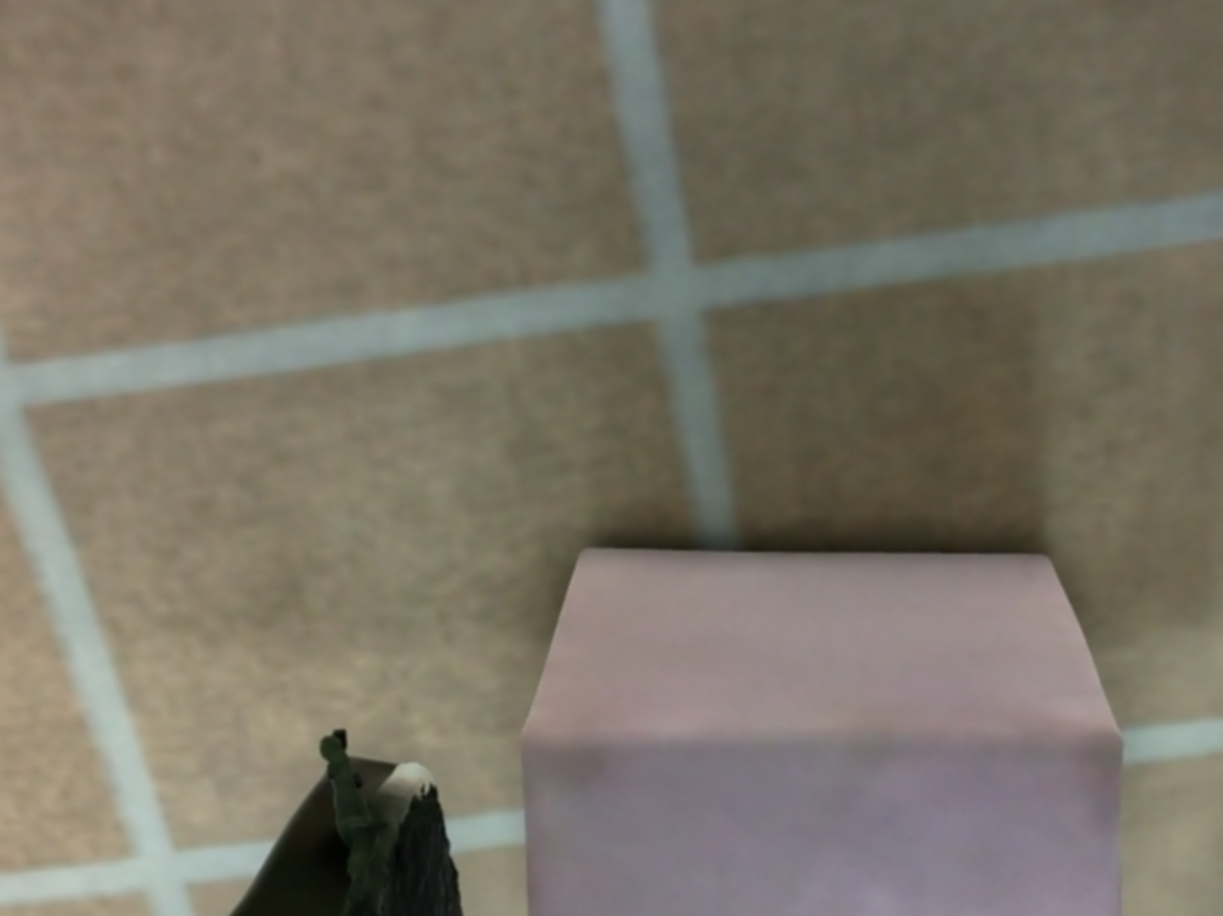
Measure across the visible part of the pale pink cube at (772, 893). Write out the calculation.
True size ~ 3.3 cm
Opposite edges: (526, 890), (1121, 898)
Size in pixels = sqrt((1121 - 526)**2 + (898 - 890)**2) = 595 px
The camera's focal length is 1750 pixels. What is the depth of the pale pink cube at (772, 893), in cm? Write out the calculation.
Distance from the camera = focal length * true size / size in pixels = 1750 * 3.3 / 595 = 9.7 cm
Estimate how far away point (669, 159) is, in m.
0.113
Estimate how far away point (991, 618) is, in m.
0.112
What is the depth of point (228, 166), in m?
0.114
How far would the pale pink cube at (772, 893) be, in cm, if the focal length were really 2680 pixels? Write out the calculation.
Distance from the camera = focal length * true size / size in pixels = 2680 * 3.3 / 595 = 14.9 cm
